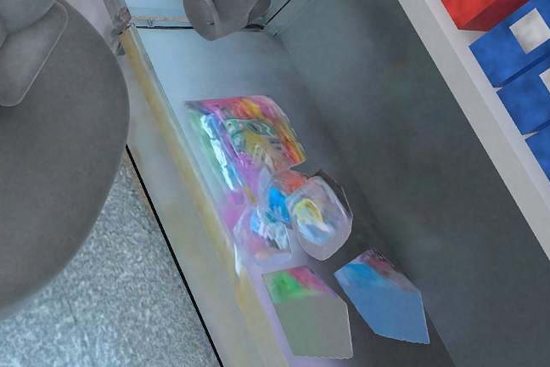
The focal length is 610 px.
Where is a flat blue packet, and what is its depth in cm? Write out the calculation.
Position in the image: (375, 302)
Opposite edges: (358, 256), (417, 342)
Size in the image = √((417 - 358)² + (342 - 256)²) = 104 px
True size ≈ 19.6 cm
Distance from the camera = focal length · true size / size in the image = 610 · 19.6 / 104 = 115.0 cm
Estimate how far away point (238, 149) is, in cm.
106.8
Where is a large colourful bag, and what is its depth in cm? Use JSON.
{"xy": [232, 138], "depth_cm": 107.1}
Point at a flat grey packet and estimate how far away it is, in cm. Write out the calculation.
Position in the image: (309, 313)
Opposite edges: (295, 267), (331, 358)
Size in the image = √((331 - 295)² + (358 - 267)²) = 98 px
True size ≈ 16.0 cm
Distance from the camera = focal length · true size / size in the image = 610 · 16.0 / 98 = 99.6 cm
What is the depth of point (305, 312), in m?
1.004
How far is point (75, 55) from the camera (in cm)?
89.5
